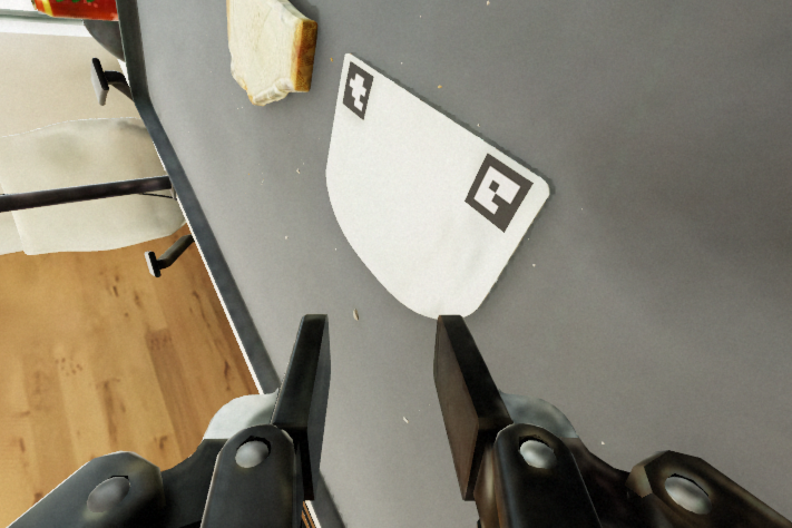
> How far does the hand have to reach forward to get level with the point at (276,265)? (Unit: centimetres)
approx. 21.4cm
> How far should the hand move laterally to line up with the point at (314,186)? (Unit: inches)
1.4in left
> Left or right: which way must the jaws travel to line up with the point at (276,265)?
left
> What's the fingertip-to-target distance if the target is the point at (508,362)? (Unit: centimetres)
approx. 6.8cm
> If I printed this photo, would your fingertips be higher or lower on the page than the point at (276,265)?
lower
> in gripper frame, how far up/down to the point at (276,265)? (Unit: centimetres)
7.9cm down
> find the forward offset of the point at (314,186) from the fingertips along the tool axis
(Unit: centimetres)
approx. 14.9cm
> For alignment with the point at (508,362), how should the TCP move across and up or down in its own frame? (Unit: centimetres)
5.2cm right, 3.3cm down
